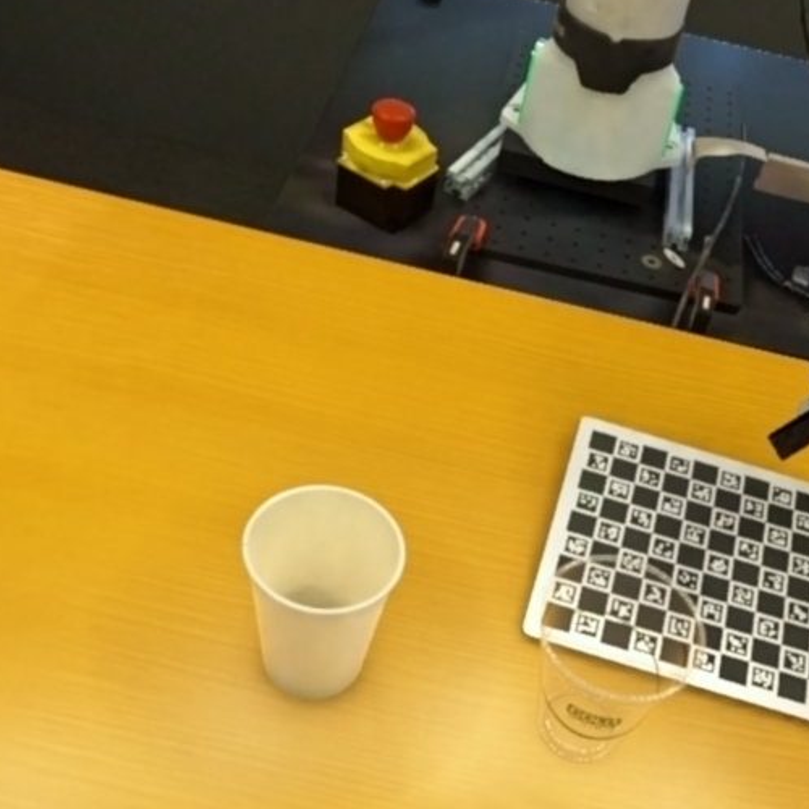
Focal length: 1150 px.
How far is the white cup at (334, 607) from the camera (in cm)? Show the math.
Actual span ≈ 12.4 cm
Opposite edges: (310, 485), (350, 684)
Span in pixels = √((350 − 310)² + (684 − 485)²) = 203 px
Depth = focal length × actual span ÷ span in pixels = 1150 × 12.4 ÷ 203 = 70.2 cm
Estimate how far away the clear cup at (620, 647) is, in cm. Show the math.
Actual span ≈ 10.5 cm
Opposite edges: (619, 556), (622, 741)
Span in pixels = √((622 − 619)² + (741 − 556)²) = 185 px
Depth = focal length × actual span ÷ span in pixels = 1150 × 10.5 ÷ 185 = 65.3 cm
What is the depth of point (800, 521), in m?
0.848
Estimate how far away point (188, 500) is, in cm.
77.4
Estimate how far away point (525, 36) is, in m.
1.397
